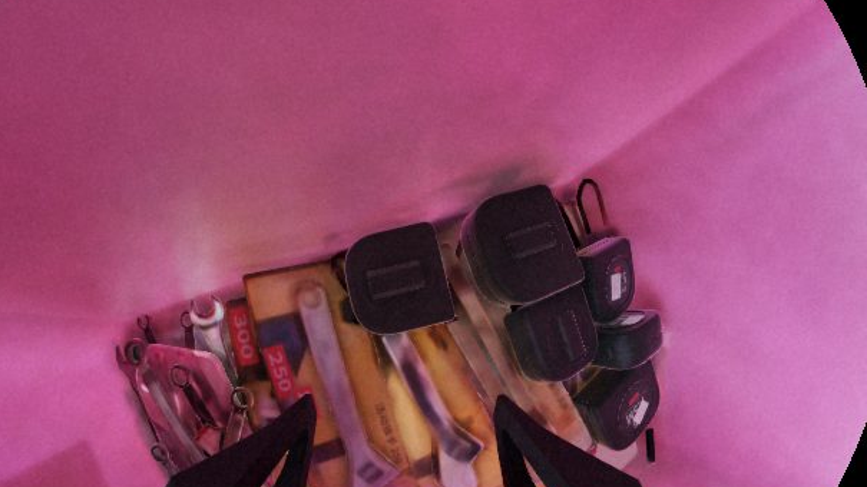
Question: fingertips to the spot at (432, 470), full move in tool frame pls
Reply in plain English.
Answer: Move the gripper 2.1 centimetres right, 14.7 centimetres down and 6.0 centimetres forward.

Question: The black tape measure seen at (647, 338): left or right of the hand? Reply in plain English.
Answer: I'm going with right.

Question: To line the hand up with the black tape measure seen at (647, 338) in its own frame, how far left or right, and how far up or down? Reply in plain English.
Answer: Aligning the claw with the black tape measure seen at (647, 338) in the gripper's own frame takes 19.3 centimetres right and 3.2 centimetres down.

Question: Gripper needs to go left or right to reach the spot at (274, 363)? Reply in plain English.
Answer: That's left.

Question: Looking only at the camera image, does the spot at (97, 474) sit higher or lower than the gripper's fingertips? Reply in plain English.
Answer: In the camera image, the spot at (97, 474) appears lower than the gripper's fingertips.

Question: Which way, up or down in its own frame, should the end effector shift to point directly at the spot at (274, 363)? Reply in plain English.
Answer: In the gripper's frame, pointing straight at the spot at (274, 363) requires the gripper to move down.

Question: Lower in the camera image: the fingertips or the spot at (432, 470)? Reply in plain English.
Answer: In the camera image, the spot at (432, 470) appears lower than the fingertips.

